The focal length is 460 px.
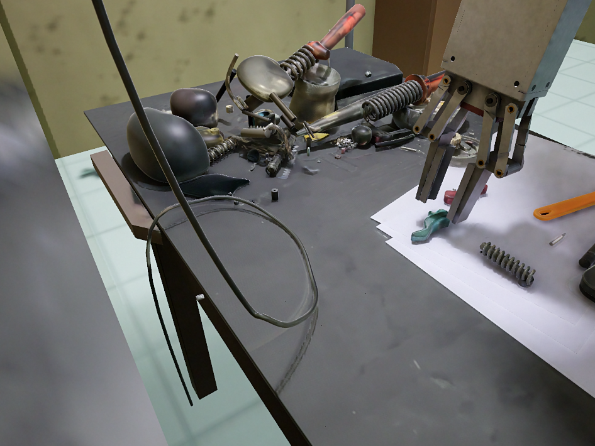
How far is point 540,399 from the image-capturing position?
330 mm

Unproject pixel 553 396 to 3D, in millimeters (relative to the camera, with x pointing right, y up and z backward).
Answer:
(182, -123, -332)

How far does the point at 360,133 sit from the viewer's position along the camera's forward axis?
2.010 ft

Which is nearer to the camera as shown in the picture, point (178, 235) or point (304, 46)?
point (178, 235)

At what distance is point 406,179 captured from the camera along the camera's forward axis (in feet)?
1.846

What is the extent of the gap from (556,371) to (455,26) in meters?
0.285

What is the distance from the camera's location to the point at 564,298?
40.3 cm

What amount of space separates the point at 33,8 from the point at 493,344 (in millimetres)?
2089

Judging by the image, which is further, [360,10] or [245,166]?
[360,10]

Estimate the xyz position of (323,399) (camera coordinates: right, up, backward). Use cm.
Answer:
(1.9, -12.7, -33.5)

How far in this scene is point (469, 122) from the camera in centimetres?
68.0

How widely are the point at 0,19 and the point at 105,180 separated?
165.4 cm

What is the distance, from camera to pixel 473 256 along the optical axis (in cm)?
44.8

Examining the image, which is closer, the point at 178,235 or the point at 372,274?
the point at 372,274

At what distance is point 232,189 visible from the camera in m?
0.547

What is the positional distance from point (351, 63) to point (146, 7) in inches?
61.76

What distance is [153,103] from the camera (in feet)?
2.529
